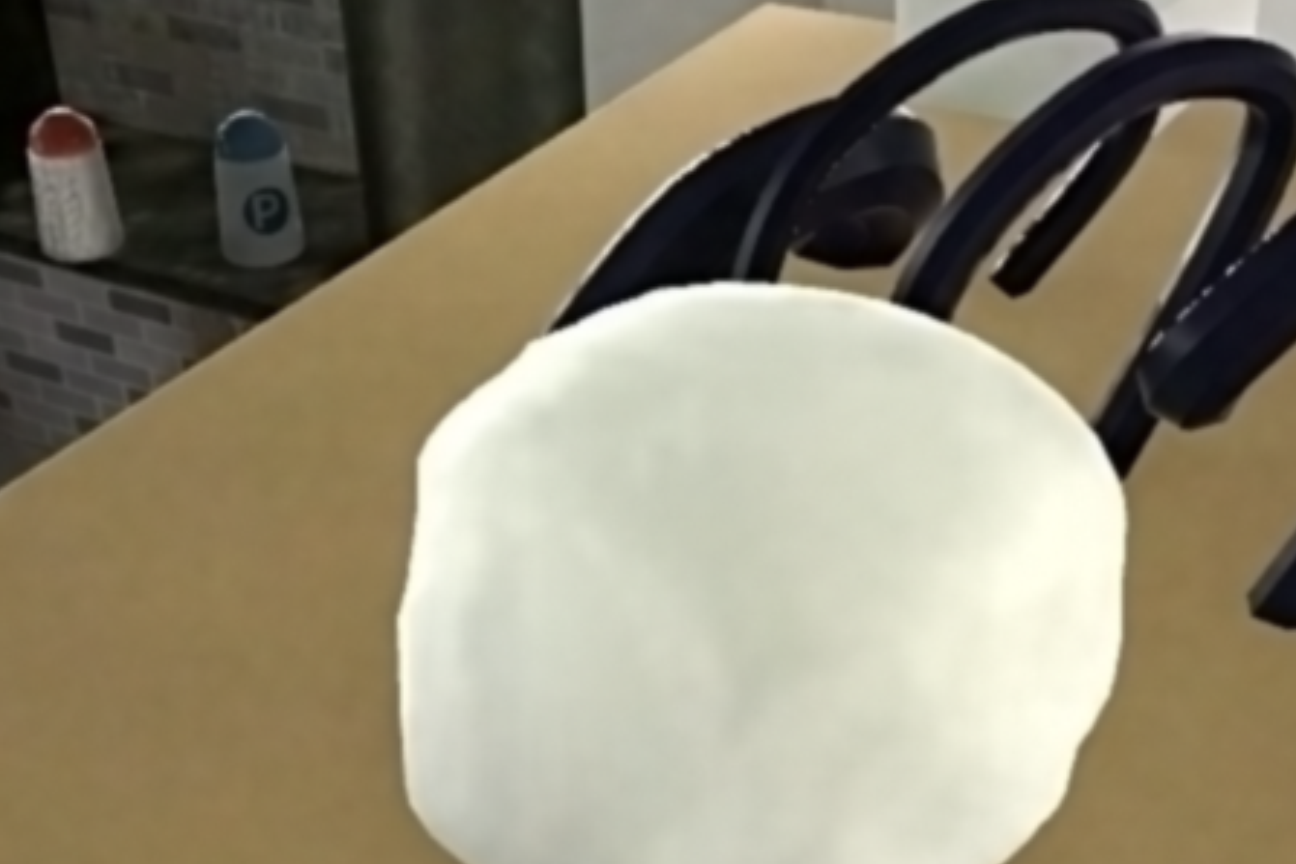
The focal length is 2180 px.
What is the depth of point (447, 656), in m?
0.179
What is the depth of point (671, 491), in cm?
17.0
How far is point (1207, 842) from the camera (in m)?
0.177
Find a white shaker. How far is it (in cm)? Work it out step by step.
Position in the image: (62, 216)
Edge pixels: (60, 110), (85, 260)
Size in pixels = √((85 - 60)² + (260 - 110)²) = 152 px
Actual size ≈ 6.2 cm
Depth = focal length · actual size / size in pixels = 2180 · 6.2 / 152 = 88.9 cm
